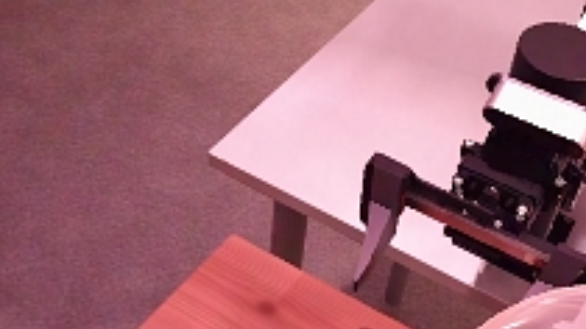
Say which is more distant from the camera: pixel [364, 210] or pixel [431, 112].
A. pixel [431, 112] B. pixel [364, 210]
A
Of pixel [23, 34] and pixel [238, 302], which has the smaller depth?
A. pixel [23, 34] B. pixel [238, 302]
B
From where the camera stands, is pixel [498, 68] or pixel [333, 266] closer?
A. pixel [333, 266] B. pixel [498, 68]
B
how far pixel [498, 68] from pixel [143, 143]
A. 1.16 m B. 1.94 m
A
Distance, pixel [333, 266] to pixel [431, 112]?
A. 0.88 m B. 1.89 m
A
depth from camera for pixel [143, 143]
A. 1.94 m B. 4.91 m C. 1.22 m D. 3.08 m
A
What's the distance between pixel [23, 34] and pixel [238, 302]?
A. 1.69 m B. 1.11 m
A
